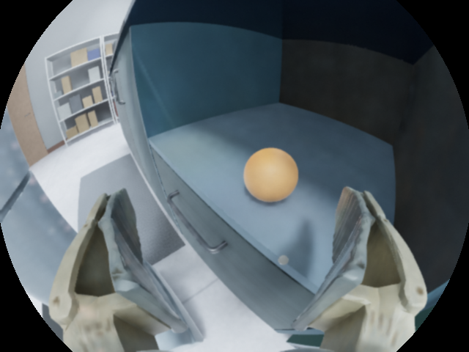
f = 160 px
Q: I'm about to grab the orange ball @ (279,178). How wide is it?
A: roughly 6.3 centimetres
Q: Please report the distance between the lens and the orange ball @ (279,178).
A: roughly 16.7 centimetres
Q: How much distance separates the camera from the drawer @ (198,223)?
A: roughly 32.0 centimetres
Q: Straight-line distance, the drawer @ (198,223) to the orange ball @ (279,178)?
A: roughly 21.6 centimetres
